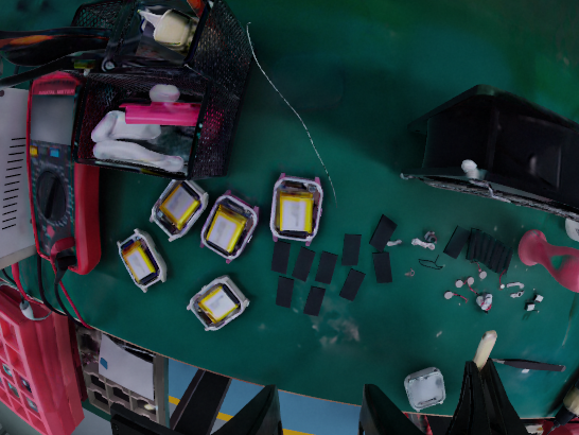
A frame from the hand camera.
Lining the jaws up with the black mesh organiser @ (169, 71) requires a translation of 7.9 cm to the left and 12.8 cm up.
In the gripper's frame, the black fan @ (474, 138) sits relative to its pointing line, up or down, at 8.8 cm up.
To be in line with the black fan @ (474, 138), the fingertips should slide 7.2 cm to the right.
